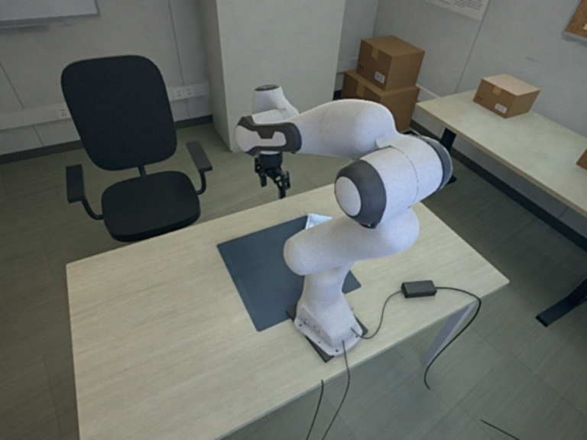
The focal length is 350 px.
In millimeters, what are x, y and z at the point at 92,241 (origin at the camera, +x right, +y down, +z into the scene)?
(-1303, 136, 2282)

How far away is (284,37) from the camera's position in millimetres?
2607

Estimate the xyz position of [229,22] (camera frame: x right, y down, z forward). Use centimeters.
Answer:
(-42.9, -132.7, 235.9)

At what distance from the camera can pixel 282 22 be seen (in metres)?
2.53

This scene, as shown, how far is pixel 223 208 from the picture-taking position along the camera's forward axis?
8.381ft

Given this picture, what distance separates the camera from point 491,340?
1907 mm

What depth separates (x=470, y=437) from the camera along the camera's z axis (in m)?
1.57

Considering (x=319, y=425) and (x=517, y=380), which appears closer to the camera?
(x=319, y=425)

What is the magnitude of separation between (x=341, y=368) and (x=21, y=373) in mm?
1606

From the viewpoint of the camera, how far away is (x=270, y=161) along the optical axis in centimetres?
101.8

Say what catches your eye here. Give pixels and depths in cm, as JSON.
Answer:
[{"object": "power adapter", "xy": [425, 288], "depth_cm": 119.5}]

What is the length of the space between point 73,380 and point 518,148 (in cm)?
256.2

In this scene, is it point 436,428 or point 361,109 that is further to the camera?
point 436,428

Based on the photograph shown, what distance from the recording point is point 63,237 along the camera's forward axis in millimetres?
2289

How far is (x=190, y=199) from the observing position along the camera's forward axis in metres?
1.89

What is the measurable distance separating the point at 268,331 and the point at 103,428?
1.590 feet

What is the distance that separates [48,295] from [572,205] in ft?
8.97

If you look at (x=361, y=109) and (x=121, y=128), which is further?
(x=121, y=128)
